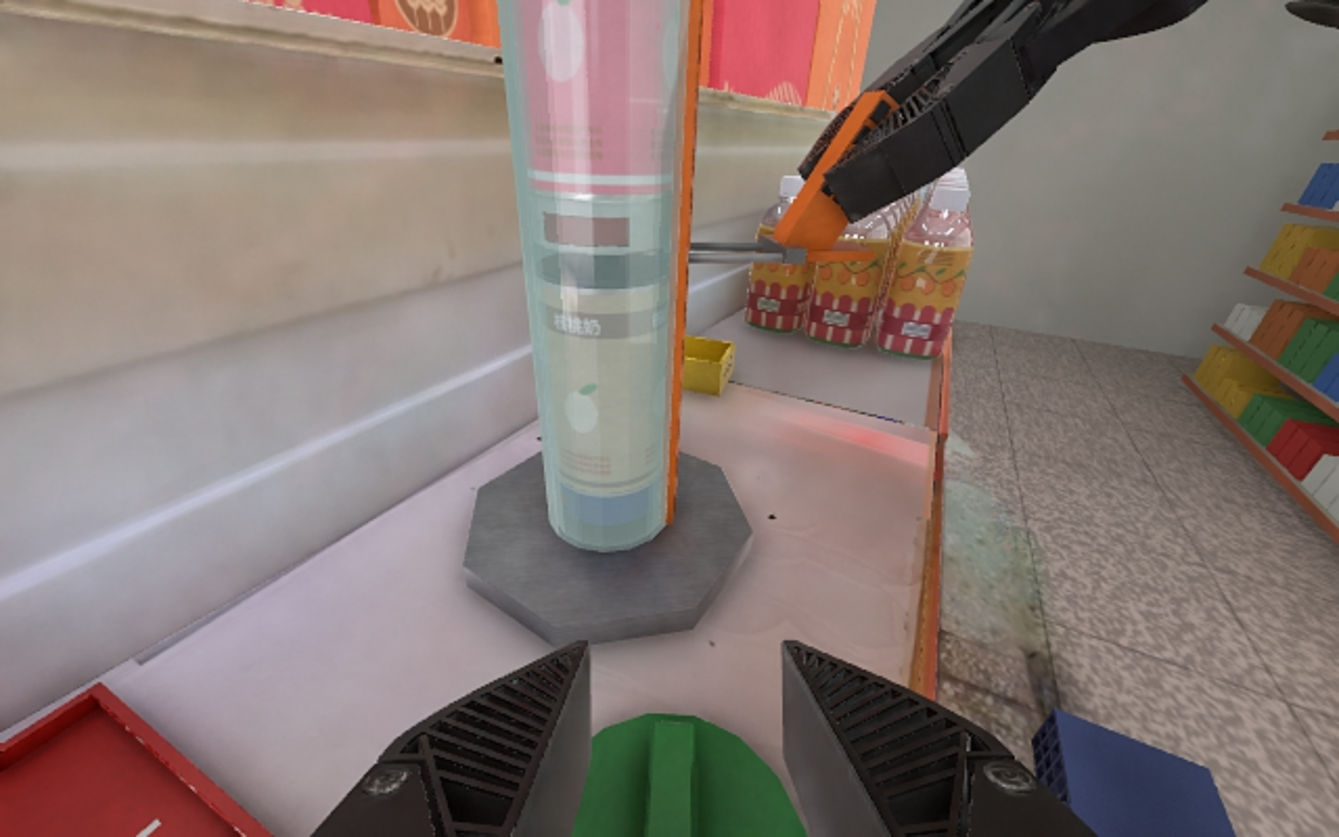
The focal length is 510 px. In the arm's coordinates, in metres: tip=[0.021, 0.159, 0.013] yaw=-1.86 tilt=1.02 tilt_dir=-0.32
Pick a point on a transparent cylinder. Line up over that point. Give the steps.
Transparent cylinder: at (622, 482)
Where the gripper would land: (675, 817)
Error right in the picture ≈ -0.025 m
Error up in the picture ≈ 0.130 m
Picture right, in the arm's axes = (cos(yaw), sin(yaw)) = (cos(-1.86), sin(-1.86)) = (-0.285, -0.958)
Picture up, in the arm's axes = (-sin(yaw), cos(yaw)) = (0.958, -0.285)
Move = error right · picture right + error up · picture up = -0.025 · (-0.285, -0.958) + 0.130 · (0.958, -0.285) = (0.132, -0.013) m
New position = tip + move = (0.021, 0.159) + (0.132, -0.013) = (0.153, 0.146) m
Distance to move = √(0.132² + (-0.013)²) = 0.133 m
Lined up before the move (within 0.02 m)? 0.133 ≥ 0.02, so no
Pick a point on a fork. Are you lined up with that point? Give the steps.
Fork: at (802, 231)
Where the gripper would land: (675, 817)
Error right in the picture ≈ 0.055 m
Error up in the picture ≈ 0.174 m
Picture right, in the arm's axes = (cos(yaw), sin(yaw)) = (cos(-1.86), sin(-1.86)) = (-0.285, -0.958)
Picture up, in the arm's axes = (-sin(yaw), cos(yaw)) = (0.958, -0.285)
Move = error right · picture right + error up · picture up = 0.055 · (-0.285, -0.958) + 0.174 · (0.958, -0.285) = (0.151, -0.102) m
New position = tip + move = (0.021, 0.159) + (0.151, -0.102) = (0.172, 0.057) m
Distance to move = √(0.151² + (-0.102)²) = 0.182 m
Lined up (within 0.02 m)? 0.182 ≥ 0.02, so no
